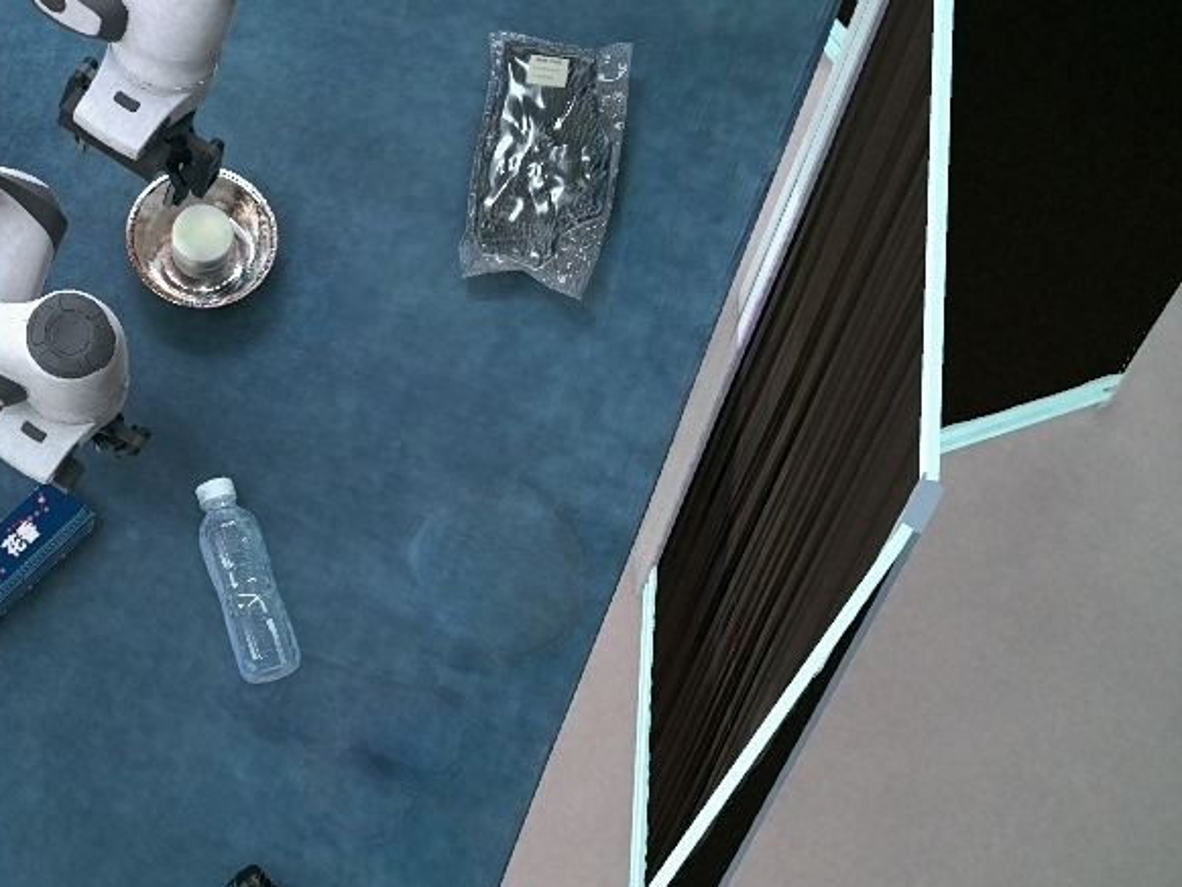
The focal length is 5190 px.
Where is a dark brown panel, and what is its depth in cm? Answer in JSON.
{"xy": [888, 271], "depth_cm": 374.9}
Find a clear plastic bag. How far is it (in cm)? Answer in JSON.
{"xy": [538, 163], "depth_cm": 455.8}
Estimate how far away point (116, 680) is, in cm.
443.2
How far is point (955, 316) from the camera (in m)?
4.854
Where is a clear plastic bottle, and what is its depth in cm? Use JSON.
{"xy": [253, 615], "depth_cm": 440.0}
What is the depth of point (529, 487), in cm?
449.7
